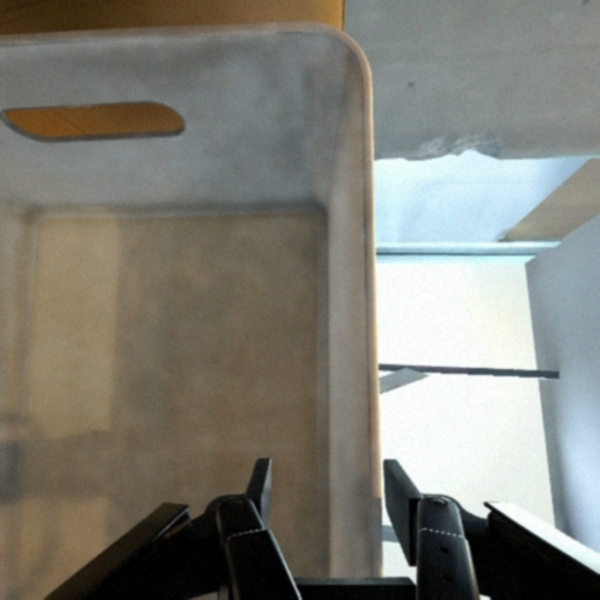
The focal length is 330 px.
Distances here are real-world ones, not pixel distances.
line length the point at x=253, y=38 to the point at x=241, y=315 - 7.6 inches.
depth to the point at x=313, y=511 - 10.4 inches.
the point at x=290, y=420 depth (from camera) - 10.7 inches.
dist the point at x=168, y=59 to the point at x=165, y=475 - 11.3 inches.
